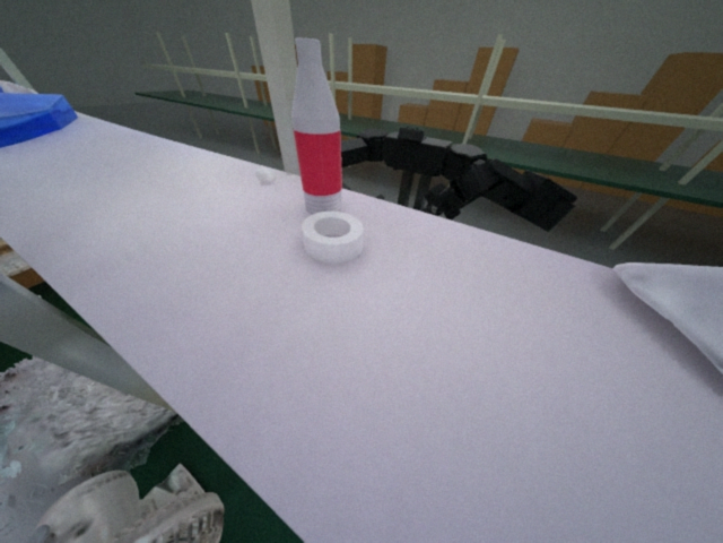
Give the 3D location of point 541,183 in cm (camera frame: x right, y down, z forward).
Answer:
(45.9, -22.3, 54.1)

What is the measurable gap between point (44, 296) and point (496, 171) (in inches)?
59.01

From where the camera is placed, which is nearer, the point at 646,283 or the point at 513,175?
the point at 646,283

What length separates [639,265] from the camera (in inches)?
10.29

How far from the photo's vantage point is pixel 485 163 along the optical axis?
20.18 inches

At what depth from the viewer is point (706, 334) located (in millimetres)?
193

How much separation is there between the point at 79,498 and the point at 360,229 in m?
0.48

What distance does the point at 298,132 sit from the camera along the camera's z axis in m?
0.28

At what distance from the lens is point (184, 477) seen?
0.43 m

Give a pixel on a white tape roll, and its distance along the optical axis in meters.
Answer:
(311,230), 0.276 meters

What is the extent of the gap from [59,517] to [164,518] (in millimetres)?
145

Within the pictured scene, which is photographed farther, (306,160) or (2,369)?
(2,369)

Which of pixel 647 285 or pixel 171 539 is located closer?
pixel 647 285

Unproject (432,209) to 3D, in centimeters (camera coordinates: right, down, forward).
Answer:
(17.6, -15.3, 52.8)

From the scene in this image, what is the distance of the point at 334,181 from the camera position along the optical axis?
12.97 inches

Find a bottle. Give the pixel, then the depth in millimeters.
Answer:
(307, 120), 267 millimeters

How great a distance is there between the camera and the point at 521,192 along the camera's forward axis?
1.797ft

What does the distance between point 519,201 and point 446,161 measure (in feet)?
1.24

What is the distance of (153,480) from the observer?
0.44 m
